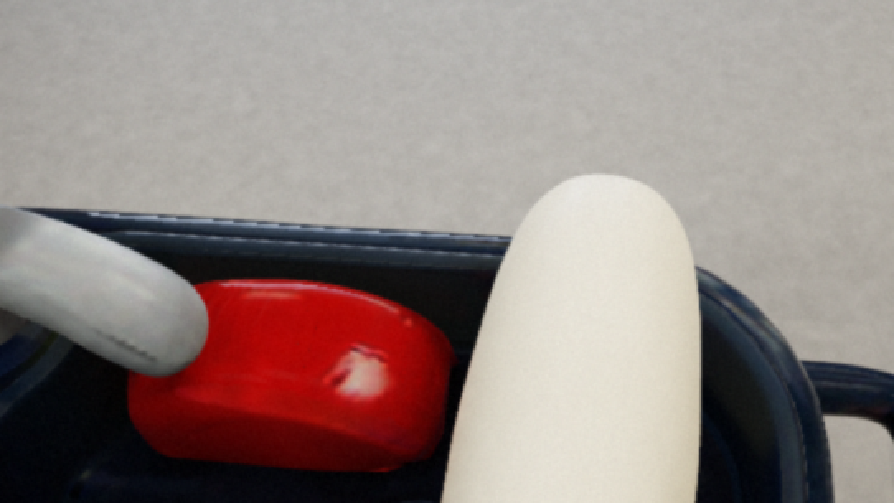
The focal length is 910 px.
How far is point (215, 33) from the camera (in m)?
1.013
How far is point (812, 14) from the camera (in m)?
1.020
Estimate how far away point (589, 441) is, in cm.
9.4
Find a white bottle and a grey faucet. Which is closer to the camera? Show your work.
White bottle: pixel (584, 338), depth ≈ 10.2 cm
Grey faucet: pixel (18, 254), depth ≈ 13.0 cm
Compare the depths: 10.2 < 13.0
Answer: white bottle
